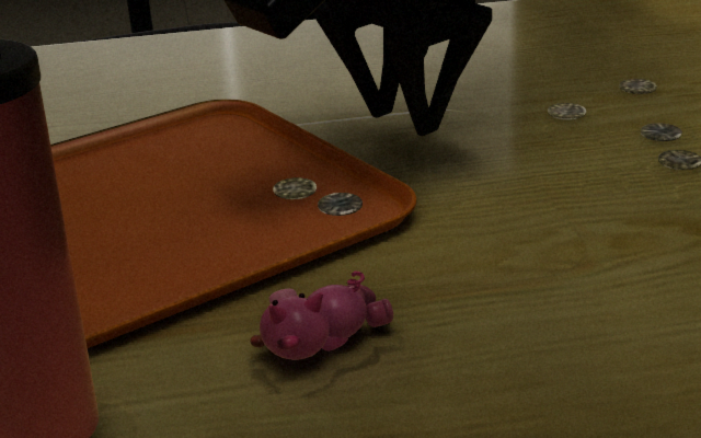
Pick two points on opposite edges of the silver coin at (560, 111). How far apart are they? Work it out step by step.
True size ≈ 2.5 cm
Edges: (547, 111), (585, 111)
Apparent size = 585 - 547 = 38 px
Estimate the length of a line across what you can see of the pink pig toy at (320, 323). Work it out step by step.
True size ≈ 2.7 cm
Edges: (311, 293), (329, 350)
Apparent size = √((329 - 311)² + (350 - 293)²) = 60 px
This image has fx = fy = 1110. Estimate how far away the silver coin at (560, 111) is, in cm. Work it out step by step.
Depth = focal length · true size / apparent size = 1110 · 2.5 / 38 = 73.0 cm
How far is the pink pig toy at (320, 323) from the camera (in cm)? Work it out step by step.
Depth = focal length · true size / apparent size = 1110 · 2.7 / 60 = 50.0 cm
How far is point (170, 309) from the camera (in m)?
0.524
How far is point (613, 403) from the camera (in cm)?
46.3
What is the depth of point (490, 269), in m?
0.562
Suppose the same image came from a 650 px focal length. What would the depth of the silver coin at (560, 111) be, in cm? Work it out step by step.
Depth = focal length · true size / apparent size = 650 · 2.5 / 38 = 42.8 cm
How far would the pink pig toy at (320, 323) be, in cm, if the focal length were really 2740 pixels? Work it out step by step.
Depth = focal length · true size / apparent size = 2740 · 2.7 / 60 = 123.3 cm
